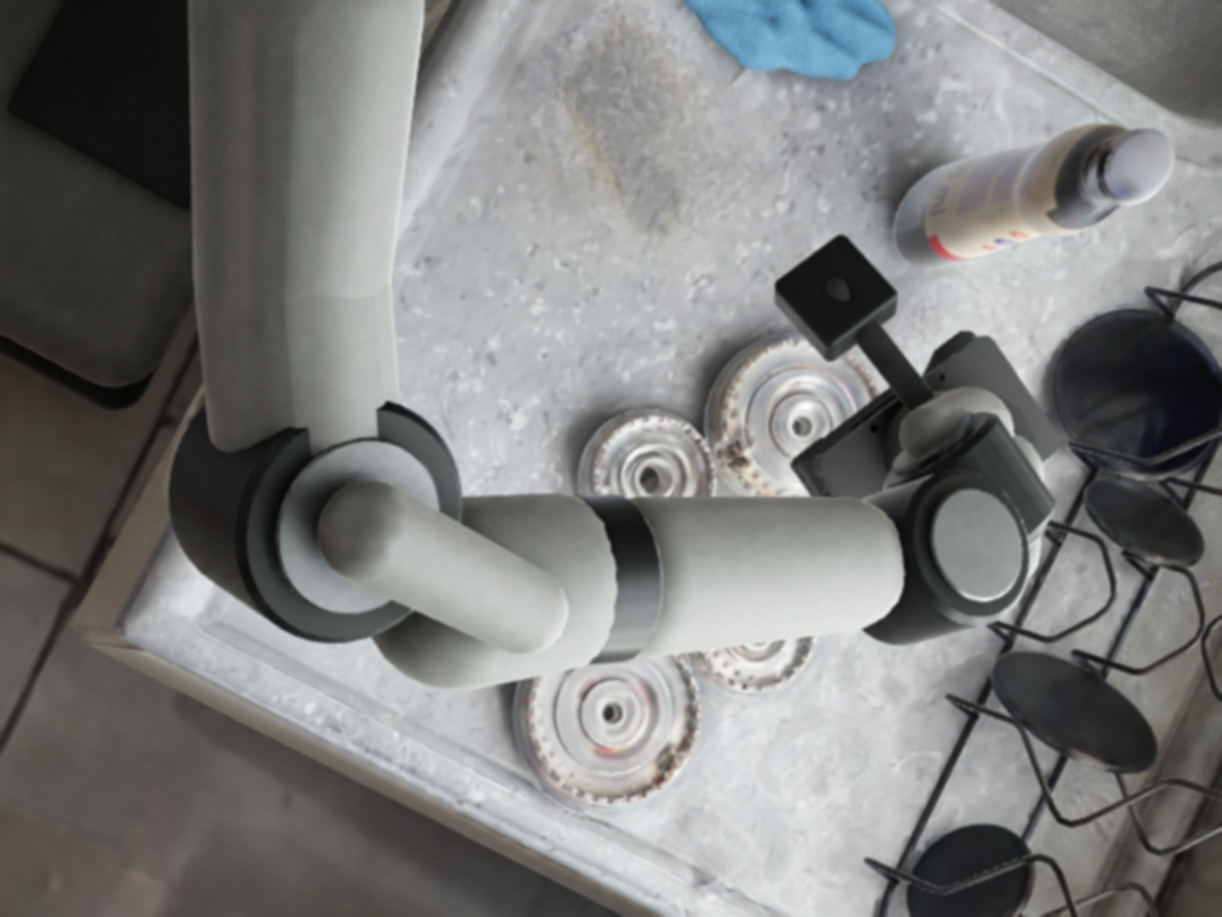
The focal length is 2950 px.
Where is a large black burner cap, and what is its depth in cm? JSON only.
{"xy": [1055, 688], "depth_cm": 153.0}
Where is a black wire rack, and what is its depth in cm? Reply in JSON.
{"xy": [1113, 658], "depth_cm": 157.1}
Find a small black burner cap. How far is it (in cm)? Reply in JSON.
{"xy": [1162, 532], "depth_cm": 154.6}
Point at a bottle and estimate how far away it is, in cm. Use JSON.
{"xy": [985, 185], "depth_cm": 144.7}
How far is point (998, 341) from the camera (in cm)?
156.4
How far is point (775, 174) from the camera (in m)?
1.531
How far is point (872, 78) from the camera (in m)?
1.548
